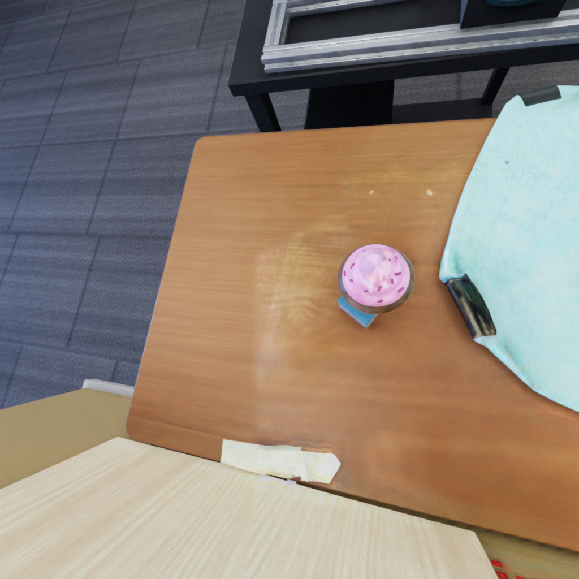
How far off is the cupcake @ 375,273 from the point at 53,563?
approx 23.2 centimetres
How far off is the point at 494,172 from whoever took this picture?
The depth is 26.3 centimetres.
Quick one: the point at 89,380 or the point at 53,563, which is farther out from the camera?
Looks like the point at 89,380.
